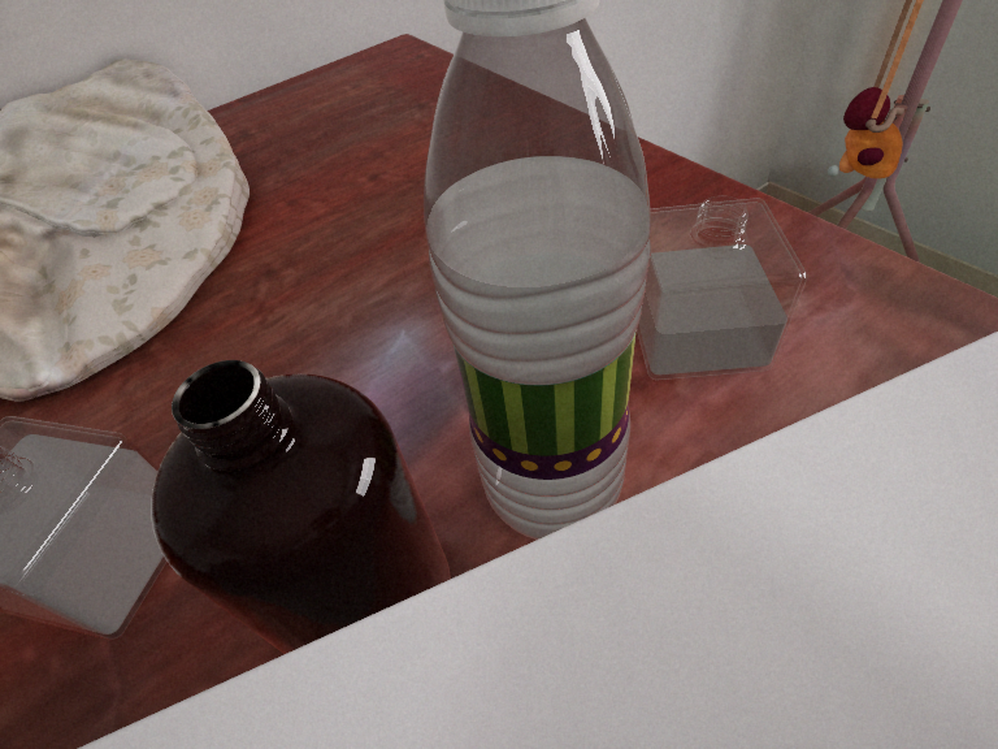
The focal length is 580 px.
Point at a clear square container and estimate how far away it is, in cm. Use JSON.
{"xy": [745, 258], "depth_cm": 27.6}
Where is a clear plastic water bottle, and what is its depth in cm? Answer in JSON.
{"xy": [500, 190], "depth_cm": 13.1}
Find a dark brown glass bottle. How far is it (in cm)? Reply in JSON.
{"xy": [294, 524], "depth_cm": 15.1}
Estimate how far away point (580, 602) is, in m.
0.119
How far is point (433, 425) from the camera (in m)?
0.316
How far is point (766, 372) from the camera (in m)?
0.316
